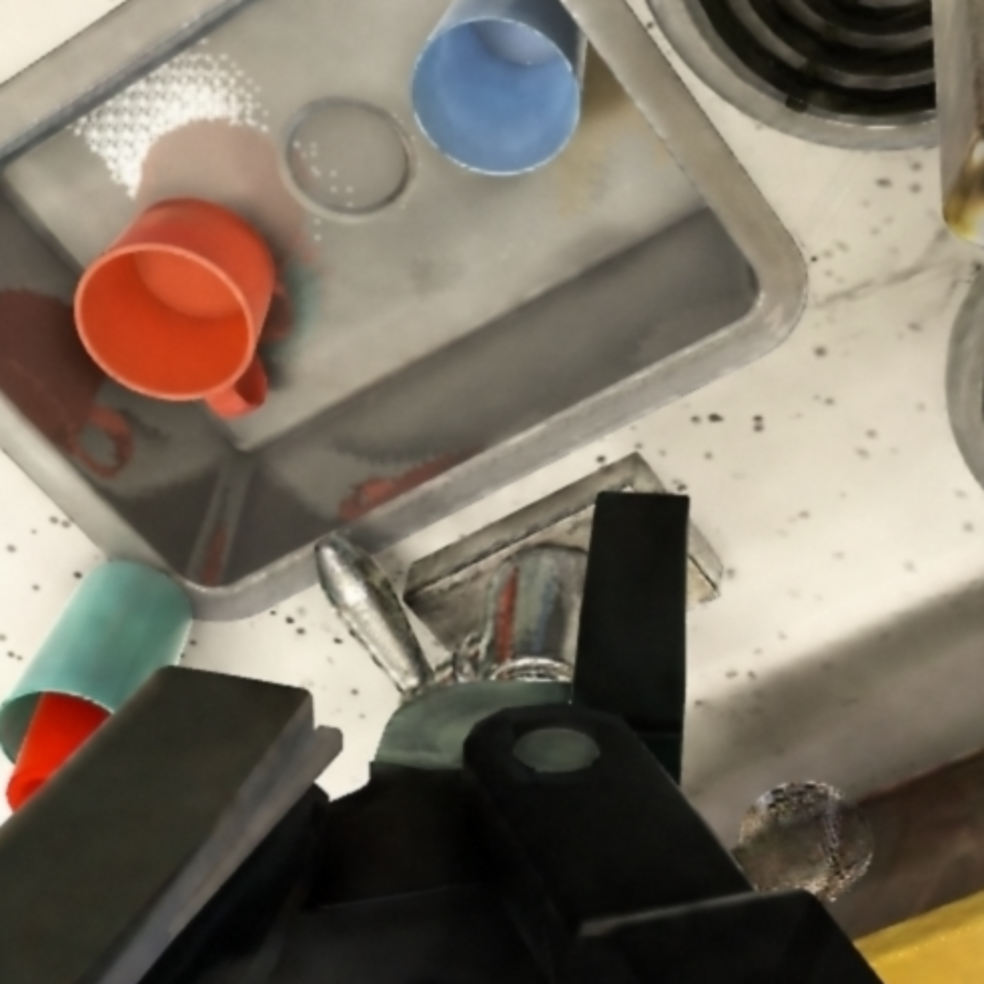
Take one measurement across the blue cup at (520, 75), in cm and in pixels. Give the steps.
Actual span ~ 4.6 cm
Opposite edges: (439, 24), (580, 114)
Span in pixels = sqrt((580 - 439)**2 + (114 - 24)**2) = 167 px
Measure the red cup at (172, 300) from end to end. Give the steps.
Actual span ~ 6.4 cm
Opposite edges: (166, 398), (180, 198)
Span in pixels = sqrt((180 - 166)**2 + (398 - 198)**2) = 200 px
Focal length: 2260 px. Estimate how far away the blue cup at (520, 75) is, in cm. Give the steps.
Distance from the camera = focal length * actual span / span in pixels = 2260 * 4.6 / 167 = 62.3 cm
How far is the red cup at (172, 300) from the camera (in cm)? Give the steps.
Distance from the camera = focal length * actual span / span in pixels = 2260 * 6.4 / 200 = 72.3 cm
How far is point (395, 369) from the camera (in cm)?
76.4
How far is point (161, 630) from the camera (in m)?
0.721
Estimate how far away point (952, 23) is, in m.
0.199
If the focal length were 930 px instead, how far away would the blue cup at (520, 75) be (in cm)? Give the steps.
Distance from the camera = focal length * actual span / span in pixels = 930 * 4.6 / 167 = 25.6 cm
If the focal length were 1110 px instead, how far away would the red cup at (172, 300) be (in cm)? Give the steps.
Distance from the camera = focal length * actual span / span in pixels = 1110 * 6.4 / 200 = 35.5 cm
